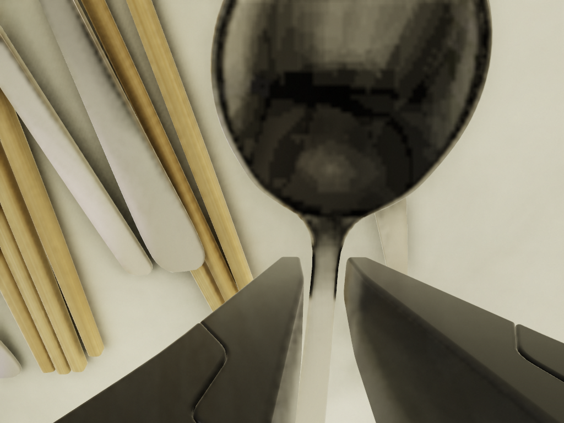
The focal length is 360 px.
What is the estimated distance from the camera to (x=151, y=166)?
0.103 m

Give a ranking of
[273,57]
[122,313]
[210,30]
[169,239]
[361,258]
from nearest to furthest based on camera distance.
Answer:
[273,57]
[361,258]
[210,30]
[169,239]
[122,313]

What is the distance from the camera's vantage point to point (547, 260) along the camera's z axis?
0.138 metres

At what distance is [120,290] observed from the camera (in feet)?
0.477

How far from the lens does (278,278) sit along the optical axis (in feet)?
0.189

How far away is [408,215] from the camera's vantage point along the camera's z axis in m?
0.126

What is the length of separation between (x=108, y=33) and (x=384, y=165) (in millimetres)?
77

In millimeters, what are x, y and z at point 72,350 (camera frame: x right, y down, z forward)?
(-91, 61, 156)

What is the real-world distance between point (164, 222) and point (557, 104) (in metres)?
0.124

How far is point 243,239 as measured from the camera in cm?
13.2

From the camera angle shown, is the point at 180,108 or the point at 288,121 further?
the point at 180,108

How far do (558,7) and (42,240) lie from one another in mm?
169

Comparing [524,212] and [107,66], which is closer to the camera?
[107,66]

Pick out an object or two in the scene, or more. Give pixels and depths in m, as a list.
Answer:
- silver utensil [21, 87]: 0.091 m
- chopstick [213, 203]: 0.116 m

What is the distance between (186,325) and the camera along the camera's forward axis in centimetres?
15.7

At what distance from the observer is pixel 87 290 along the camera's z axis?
0.145 metres

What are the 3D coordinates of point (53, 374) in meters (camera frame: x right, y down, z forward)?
(-0.113, 0.080, 0.176)
